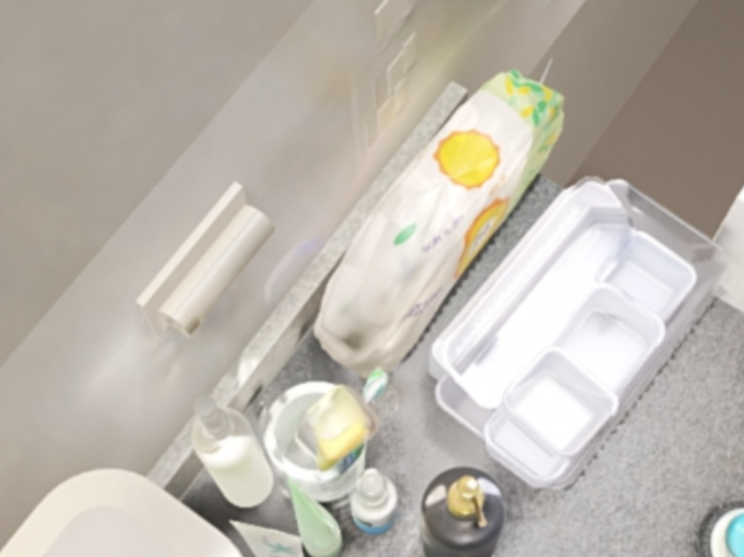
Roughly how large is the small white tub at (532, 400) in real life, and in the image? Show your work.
Real size ≈ 8.4 cm
Edge pixels: (522, 371), (594, 435)
Size in the image = sqrt((594 - 522)^2 + (435 - 371)^2) = 96 px
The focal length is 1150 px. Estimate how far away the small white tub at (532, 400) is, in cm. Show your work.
Depth = focal length * real size / size in the image = 1150 * 8.4 / 96 = 100.6 cm
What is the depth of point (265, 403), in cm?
110.5
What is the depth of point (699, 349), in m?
1.13
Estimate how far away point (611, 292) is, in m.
1.07
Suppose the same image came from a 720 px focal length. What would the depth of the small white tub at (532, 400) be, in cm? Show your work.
Depth = focal length * real size / size in the image = 720 * 8.4 / 96 = 63.0 cm
